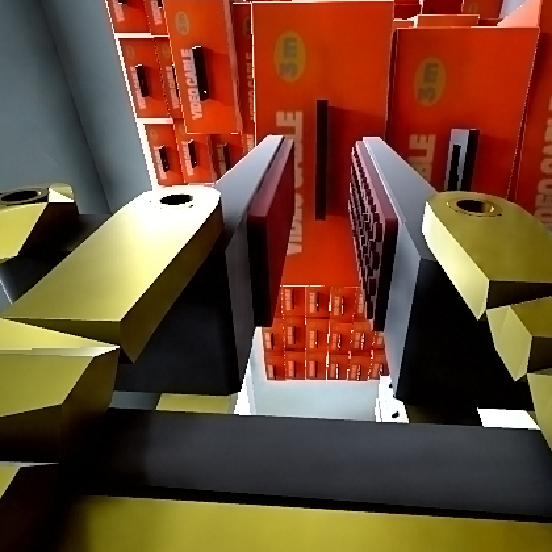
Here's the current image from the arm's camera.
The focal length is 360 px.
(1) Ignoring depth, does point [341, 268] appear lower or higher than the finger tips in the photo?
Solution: lower
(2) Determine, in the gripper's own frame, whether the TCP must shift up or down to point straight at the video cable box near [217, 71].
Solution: up
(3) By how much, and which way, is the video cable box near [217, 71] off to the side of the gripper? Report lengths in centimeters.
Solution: 8.5 left
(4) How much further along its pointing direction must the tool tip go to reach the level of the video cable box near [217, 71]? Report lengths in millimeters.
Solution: 209
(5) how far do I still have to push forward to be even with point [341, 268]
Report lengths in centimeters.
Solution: 1.7
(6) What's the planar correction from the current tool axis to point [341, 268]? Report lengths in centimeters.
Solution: 0.8 right, 4.1 down
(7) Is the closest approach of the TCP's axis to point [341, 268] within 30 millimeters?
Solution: no
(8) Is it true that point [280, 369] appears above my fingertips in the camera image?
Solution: no
